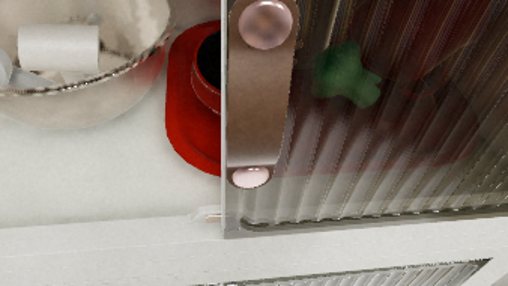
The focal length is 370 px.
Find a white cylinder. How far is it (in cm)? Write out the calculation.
Position in the image: (65, 47)
Edge pixels: (58, 24), (58, 71)
Span in pixels = 71 - 24 = 47 px
Physical span ≈ 3.3 cm
Depth = focal length · physical span / span in pixels = 370 · 3.3 / 47 = 26.0 cm
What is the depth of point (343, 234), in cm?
21.7
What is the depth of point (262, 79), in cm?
11.6
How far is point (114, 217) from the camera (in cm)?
25.6
